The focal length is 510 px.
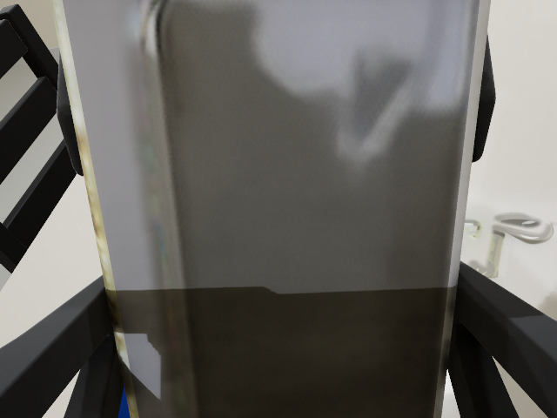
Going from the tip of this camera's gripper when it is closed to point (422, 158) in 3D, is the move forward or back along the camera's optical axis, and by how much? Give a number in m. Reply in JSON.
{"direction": "back", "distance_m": 0.027}

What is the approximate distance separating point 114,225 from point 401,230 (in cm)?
5.4

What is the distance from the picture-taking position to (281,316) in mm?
104

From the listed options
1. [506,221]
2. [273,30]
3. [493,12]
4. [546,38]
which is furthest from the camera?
[493,12]

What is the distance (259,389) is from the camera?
0.111m

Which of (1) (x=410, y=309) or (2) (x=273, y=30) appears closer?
(2) (x=273, y=30)

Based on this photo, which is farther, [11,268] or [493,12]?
[11,268]

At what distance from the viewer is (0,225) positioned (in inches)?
36.74

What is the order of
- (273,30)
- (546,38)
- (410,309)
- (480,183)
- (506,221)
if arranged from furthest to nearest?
(546,38), (480,183), (506,221), (410,309), (273,30)

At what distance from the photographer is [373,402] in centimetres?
11.3

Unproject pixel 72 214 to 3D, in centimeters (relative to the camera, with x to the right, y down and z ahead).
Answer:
(-30.9, 0.9, 76.2)

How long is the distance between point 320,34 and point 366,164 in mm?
24

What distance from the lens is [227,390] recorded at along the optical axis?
111 millimetres

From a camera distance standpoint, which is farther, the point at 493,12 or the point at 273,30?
the point at 493,12

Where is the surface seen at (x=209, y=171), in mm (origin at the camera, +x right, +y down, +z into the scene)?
(-12, -7, 91)

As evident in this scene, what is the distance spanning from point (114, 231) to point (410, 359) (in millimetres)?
67

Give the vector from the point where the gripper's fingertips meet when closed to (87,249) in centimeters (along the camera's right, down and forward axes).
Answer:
(-26.3, 3.8, 57.7)

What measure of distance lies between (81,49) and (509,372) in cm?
8.8

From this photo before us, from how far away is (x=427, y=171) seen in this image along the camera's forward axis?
9.2cm

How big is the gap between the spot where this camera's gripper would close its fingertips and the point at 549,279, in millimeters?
437

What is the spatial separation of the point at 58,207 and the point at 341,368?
0.765 meters

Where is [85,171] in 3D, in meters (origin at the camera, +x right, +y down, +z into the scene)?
(-0.035, -0.007, 0.092)

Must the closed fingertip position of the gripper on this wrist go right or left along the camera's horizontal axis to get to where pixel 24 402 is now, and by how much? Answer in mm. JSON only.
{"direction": "left", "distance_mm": 37}

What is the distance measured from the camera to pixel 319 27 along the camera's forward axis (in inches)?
3.24

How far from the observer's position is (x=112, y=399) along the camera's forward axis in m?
0.106

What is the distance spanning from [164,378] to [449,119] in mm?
78

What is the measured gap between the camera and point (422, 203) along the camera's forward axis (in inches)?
3.72
